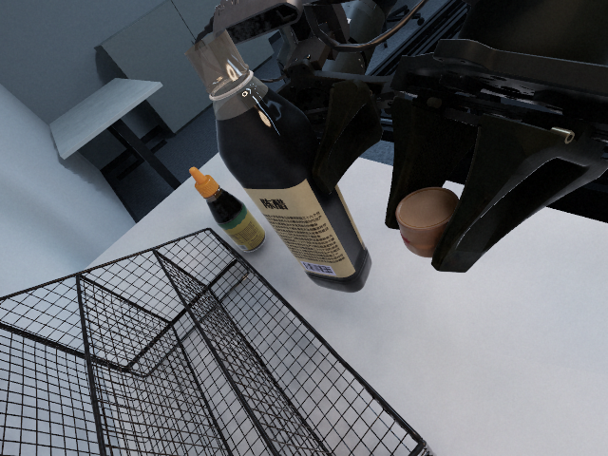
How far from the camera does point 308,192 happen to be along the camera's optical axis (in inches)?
8.26

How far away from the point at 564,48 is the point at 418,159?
0.230 ft

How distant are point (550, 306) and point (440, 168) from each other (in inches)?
9.96

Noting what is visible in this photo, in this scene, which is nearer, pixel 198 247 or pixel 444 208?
pixel 444 208

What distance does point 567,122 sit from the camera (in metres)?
0.107

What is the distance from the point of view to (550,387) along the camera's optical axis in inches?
10.80

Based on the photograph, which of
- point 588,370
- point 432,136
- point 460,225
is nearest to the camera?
point 460,225

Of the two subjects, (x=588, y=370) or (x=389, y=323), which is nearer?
(x=588, y=370)

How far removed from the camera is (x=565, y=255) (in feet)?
1.108

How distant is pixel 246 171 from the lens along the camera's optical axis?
0.208 m

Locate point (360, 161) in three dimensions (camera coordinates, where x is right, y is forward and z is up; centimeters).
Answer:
(10.9, 58.7, 12.8)

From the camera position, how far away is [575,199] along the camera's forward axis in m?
0.635

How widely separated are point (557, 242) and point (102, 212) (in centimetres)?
187.3

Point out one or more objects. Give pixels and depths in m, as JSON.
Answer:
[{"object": "black wire rack", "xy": [102, 451], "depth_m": 0.191}, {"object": "dark vinegar bottle", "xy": [332, 259], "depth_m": 0.262}, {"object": "seasoning bottle", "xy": [250, 240], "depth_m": 0.526}]

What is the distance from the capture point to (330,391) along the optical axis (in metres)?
0.347

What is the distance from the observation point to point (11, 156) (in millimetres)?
1143

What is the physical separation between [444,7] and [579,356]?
94.9 centimetres

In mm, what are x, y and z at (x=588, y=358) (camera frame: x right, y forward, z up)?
(258, 276, -119)
